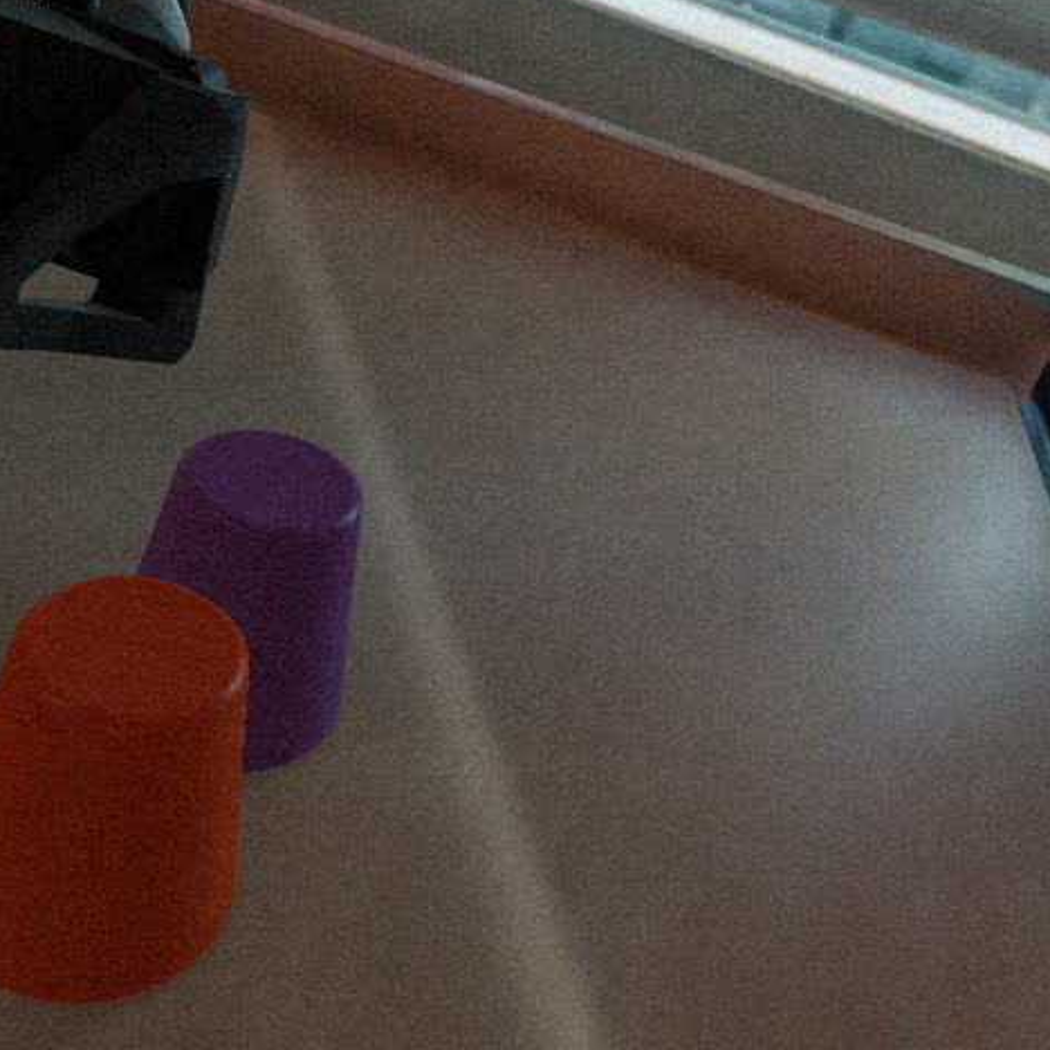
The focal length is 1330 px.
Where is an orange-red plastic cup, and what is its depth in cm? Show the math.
Pixel: (90, 851)
Edge pixels: (41, 1000), (186, 588)
Span in the image = √((186 - 41)² + (1000 - 588)²) = 437 px
Actual span ≈ 10.5 cm
Distance from the camera = focal length · actual span / span in the image = 1330 · 10.5 / 437 = 32.0 cm
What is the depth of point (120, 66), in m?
0.302
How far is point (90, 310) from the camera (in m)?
0.291
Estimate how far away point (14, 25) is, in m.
0.302
